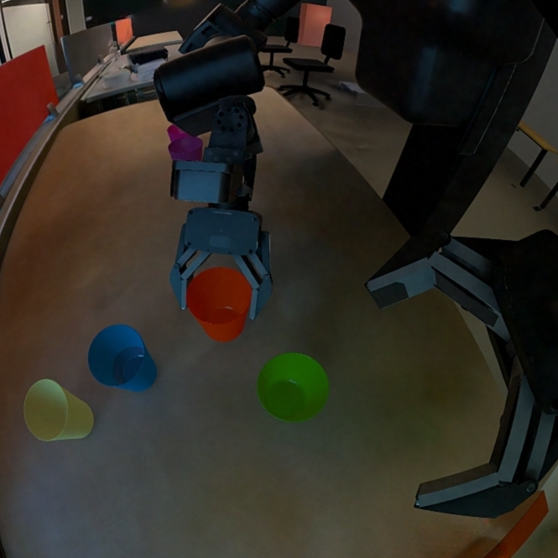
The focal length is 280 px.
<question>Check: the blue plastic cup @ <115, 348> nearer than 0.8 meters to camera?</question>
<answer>Yes</answer>
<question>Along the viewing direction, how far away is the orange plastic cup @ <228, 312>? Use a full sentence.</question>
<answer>From the lens, the orange plastic cup @ <228, 312> is about 0.397 meters away.</answer>
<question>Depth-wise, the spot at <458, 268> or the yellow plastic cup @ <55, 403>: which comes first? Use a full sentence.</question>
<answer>The spot at <458, 268> and the yellow plastic cup @ <55, 403> differ in depth, and the closer of them is the spot at <458, 268>.</answer>
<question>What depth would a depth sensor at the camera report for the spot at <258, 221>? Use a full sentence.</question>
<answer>The spot at <258, 221> lies at roughly 0.280 meters from the camera.</answer>
